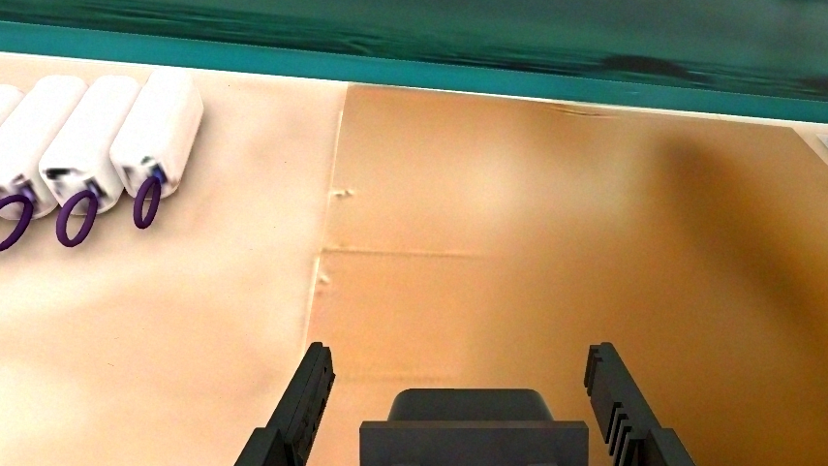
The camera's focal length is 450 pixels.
from the fingertips, is pixel 223,85 under 0.17 metres away
Answer:
Nope
How far off are the gripper fingertips from the white rounded block located at 82,147?
Answer:
0.262 metres
How much lateral travel brings the tool tip in line with pixel 727,213?
Answer:
0.220 metres to the right
If the hand keeps moving straight where it points, how far until the fingertips are level with pixel 727,213?
Answer:
0.225 metres
